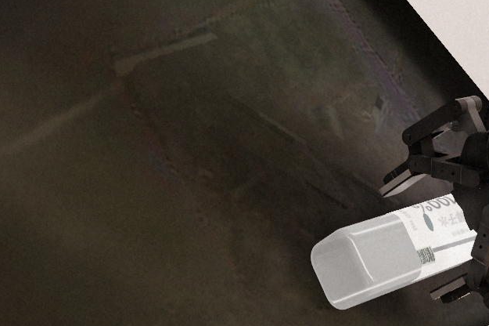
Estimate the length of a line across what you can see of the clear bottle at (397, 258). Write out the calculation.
Real span ≈ 5.7 cm
Edges: (381, 215), (408, 285)
Span in pixels = √((408 - 381)² + (285 - 215)²) = 75 px
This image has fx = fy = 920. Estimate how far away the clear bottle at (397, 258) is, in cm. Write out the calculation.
Depth = focal length · real span / span in pixels = 920 · 5.7 / 75 = 69.9 cm
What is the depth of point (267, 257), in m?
0.661
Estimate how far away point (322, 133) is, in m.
0.739
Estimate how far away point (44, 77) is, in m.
0.623
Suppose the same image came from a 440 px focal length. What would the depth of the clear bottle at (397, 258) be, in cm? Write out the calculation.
Depth = focal length · real span / span in pixels = 440 · 5.7 / 75 = 33.4 cm
